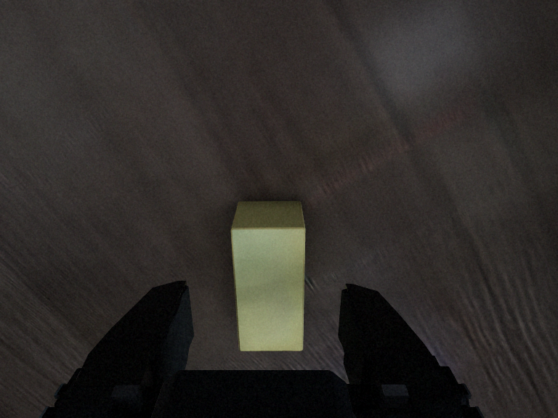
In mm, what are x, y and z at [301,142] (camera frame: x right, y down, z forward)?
(9, -28, 152)

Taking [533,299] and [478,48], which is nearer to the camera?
[478,48]

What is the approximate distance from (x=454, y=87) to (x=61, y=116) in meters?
0.159

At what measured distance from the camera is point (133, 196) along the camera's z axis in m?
0.162

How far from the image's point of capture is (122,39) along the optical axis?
5.40 inches

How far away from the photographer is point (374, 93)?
0.473 feet

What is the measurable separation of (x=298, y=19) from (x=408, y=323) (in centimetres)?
15.3

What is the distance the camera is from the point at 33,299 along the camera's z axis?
0.184 metres

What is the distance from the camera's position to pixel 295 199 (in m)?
0.162

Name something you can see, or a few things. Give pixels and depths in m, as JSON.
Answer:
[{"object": "yellow cuboid", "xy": [260, 289], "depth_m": 0.147}]

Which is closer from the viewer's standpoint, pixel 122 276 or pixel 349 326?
pixel 349 326

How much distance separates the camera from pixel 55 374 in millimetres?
204

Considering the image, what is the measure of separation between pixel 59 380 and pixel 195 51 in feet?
0.641

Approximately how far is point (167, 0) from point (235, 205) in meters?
0.083

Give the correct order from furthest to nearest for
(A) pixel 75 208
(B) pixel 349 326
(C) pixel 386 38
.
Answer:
(A) pixel 75 208 > (C) pixel 386 38 > (B) pixel 349 326

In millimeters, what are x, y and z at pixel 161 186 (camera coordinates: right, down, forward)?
(-52, -10, 160)

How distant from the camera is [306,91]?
0.473ft

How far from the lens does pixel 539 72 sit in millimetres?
141
